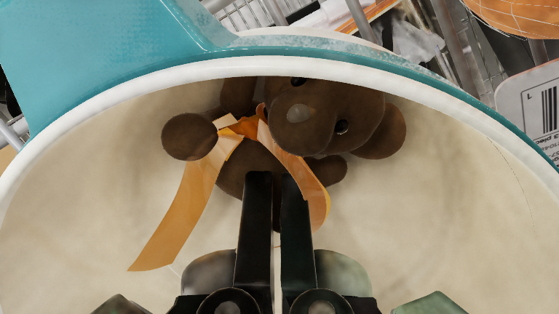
**Question:** Not the pixel distance, the real one: how far is the spot at (375, 238) from the spot at (114, 169) in millimetres?
**Answer:** 91 mm.

**Question:** Straight-line distance, the spot at (62, 297) to the spot at (1, 195) in millimetres?
**Answer:** 50 mm.

**Question:** Does the spot at (114, 169) appear deeper in the image than the spot at (40, 184)? Yes or no?
**Answer:** Yes.

**Question:** whats closer to the camera the spot at (490, 71) or the spot at (1, 195)
**Answer:** The spot at (1, 195).

**Question:** Which is nearer in depth, the spot at (62, 297) or the spot at (193, 1)?
**Answer:** The spot at (193, 1).

**Question:** Give me the depth of the spot at (375, 238). (Unit: millimetres)
**Answer:** 134 mm.

